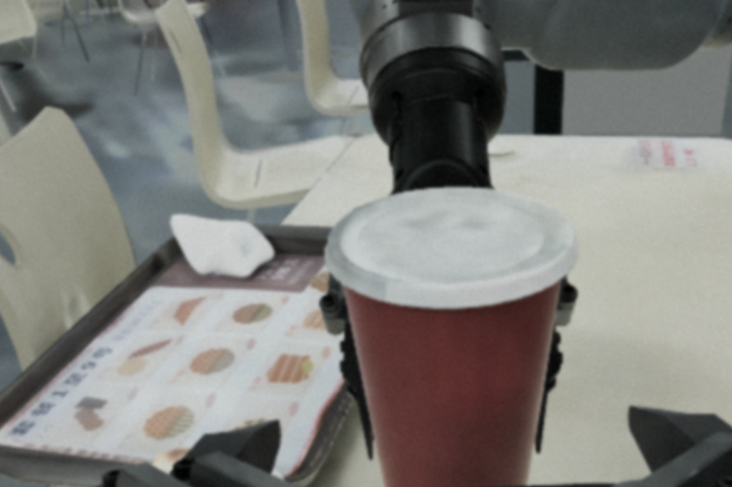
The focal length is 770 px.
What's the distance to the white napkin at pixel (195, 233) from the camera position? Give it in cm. around 84.5 centimetres
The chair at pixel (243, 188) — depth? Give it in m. around 2.023 metres
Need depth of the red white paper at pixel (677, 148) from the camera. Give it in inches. around 44.5 inches
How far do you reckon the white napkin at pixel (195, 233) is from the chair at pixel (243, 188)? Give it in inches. around 48.7 inches
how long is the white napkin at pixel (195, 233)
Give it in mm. around 106 millimetres
